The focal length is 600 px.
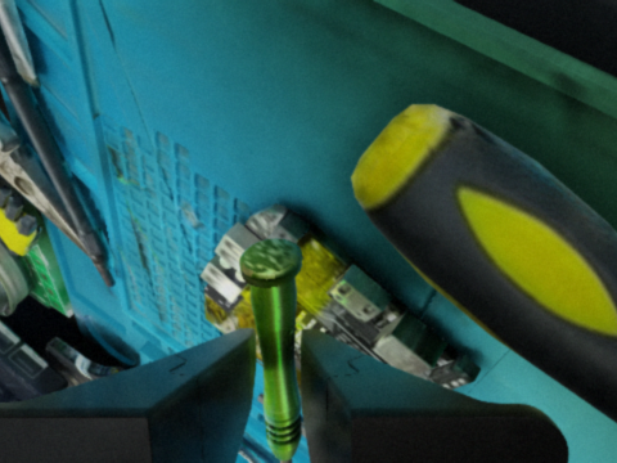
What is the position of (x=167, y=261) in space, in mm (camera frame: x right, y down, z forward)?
(-57, 12, 242)

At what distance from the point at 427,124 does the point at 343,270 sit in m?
0.074

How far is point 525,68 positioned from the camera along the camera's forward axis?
0.105 m

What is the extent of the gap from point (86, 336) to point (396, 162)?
317 millimetres

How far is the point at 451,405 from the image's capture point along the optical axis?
0.081 m

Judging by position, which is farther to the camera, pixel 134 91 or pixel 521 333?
pixel 134 91

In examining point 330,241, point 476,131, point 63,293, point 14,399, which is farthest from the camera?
point 14,399

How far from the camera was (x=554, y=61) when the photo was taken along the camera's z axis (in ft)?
0.334

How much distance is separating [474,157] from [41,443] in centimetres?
7.7

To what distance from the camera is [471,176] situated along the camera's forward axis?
0.097m

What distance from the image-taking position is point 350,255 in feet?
0.547

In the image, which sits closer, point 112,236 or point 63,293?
point 112,236

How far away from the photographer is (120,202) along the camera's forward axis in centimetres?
23.4

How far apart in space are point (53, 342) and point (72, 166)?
14.7 centimetres

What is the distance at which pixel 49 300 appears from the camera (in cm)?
35.1

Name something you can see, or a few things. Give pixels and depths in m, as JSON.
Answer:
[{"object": "green precision screwdriver", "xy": [271, 291], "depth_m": 0.128}, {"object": "needle nose pliers", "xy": [12, 167], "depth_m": 0.232}]

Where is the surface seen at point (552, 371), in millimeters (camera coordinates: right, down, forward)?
(44, 25, 108)

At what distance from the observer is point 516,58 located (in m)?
0.105
